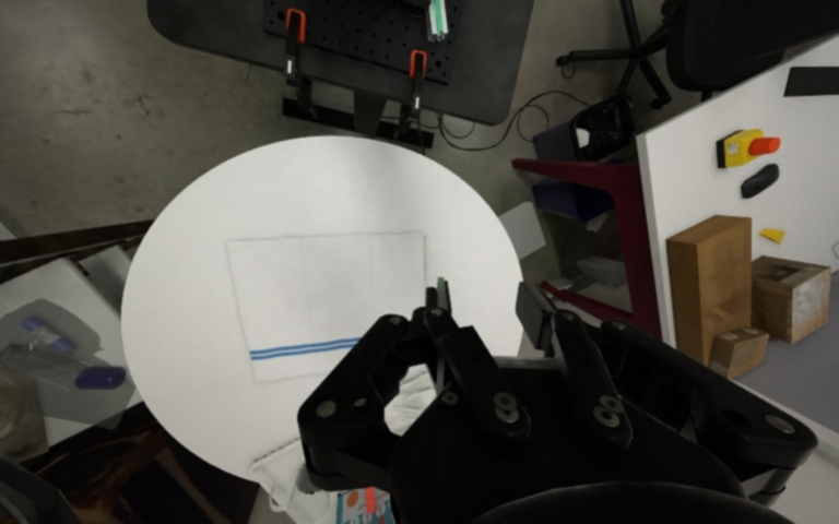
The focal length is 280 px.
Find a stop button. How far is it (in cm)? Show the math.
Position in the image: (737, 154)
Opposite edges: (739, 129), (751, 160)
Span in pixels = √((751 − 739)² + (160 − 129)²) = 33 px
Real span ≈ 9.0 cm
Depth = focal length × real span / span in pixels = 280 × 9.0 / 33 = 76.4 cm
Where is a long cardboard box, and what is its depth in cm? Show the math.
Position in the image: (708, 310)
Opposite edges: (708, 218), (708, 361)
Span in pixels = 361 − 218 = 143 px
Real span ≈ 43.4 cm
Depth = focal length × real span / span in pixels = 280 × 43.4 / 143 = 85.0 cm
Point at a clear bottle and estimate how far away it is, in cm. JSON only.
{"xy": [69, 374], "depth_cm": 62.5}
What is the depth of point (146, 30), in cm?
96.3
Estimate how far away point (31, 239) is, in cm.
54.2
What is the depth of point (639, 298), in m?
0.983
